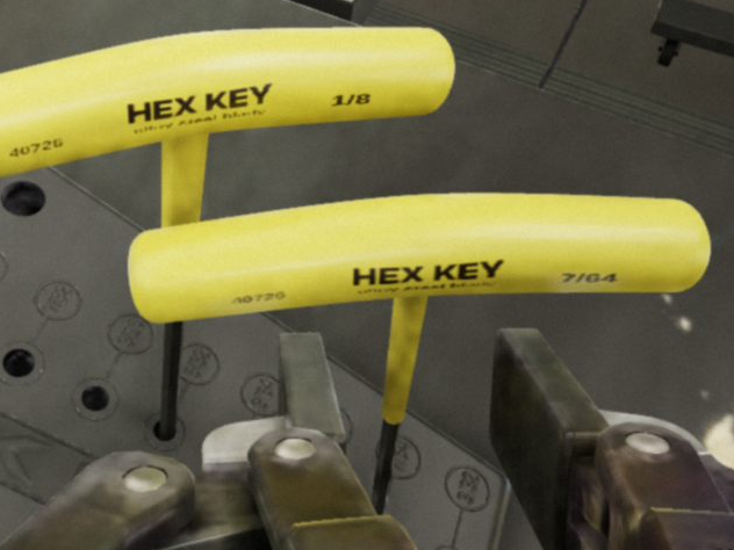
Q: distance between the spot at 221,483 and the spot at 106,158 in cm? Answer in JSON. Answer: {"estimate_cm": 17.7}
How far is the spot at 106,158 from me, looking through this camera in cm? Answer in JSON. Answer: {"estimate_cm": 28.2}
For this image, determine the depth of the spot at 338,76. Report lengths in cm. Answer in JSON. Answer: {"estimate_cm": 13.7}
